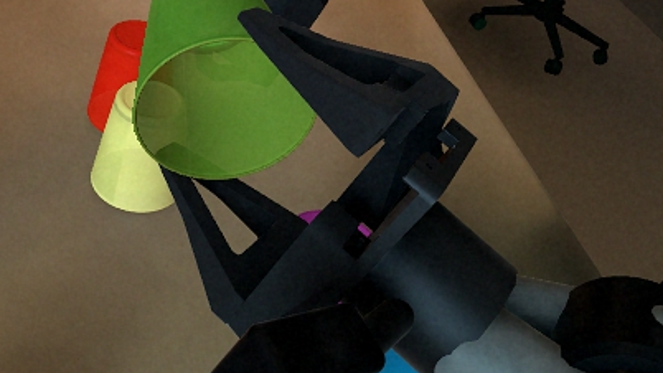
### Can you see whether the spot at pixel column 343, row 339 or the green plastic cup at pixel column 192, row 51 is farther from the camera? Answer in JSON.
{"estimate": "green plastic cup at pixel column 192, row 51"}

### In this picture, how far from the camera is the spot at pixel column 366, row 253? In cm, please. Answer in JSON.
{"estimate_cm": 23.1}

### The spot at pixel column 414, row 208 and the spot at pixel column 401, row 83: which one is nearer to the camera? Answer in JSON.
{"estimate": "spot at pixel column 414, row 208"}

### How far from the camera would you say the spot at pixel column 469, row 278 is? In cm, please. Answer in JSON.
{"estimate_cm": 23.8}

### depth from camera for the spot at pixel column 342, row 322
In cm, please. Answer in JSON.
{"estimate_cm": 18.9}

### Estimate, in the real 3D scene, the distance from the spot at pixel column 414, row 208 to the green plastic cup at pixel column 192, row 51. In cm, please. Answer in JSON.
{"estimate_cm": 17.3}

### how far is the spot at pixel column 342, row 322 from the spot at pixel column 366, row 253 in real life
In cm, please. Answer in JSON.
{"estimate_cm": 4.5}

